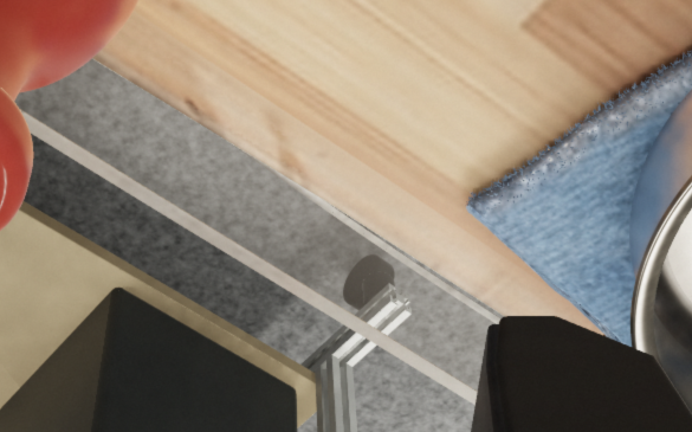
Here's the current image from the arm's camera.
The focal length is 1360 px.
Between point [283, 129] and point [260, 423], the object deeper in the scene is point [260, 423].
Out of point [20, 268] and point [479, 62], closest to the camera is point [479, 62].
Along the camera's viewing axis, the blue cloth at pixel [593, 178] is 246 mm out.
